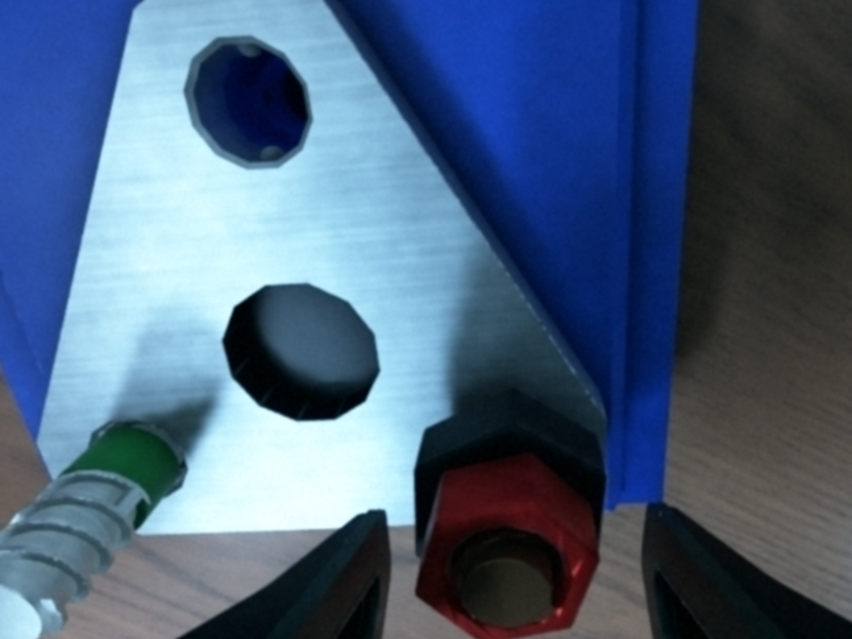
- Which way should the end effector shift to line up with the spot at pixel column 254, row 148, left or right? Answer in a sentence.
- In the photo, the spot at pixel column 254, row 148 is found to the left of the gripper.
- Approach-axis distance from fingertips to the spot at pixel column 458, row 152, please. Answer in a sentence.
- Looking down the gripper's axis, the fingertips are behind the spot at pixel column 458, row 152 by 4.4 cm.
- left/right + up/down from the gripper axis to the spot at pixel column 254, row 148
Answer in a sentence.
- The in-plane displacement from the gripper axis to the spot at pixel column 254, row 148 amounts to 5.5 cm to the left and 6.7 cm up.
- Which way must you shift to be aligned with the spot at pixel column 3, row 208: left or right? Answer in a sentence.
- The spot at pixel column 3, row 208 is positioned to the gripper's left.
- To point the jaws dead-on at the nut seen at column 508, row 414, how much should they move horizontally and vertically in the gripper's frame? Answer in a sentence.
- The sideways and vertical offset from the gripper's axis to the nut seen at column 508, row 414 is 0.1 cm to the left and 2.3 cm up.
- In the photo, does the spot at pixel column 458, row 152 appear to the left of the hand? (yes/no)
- Yes
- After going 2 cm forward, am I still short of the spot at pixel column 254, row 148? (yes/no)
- Yes
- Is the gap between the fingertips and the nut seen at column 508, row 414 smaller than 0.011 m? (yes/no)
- No
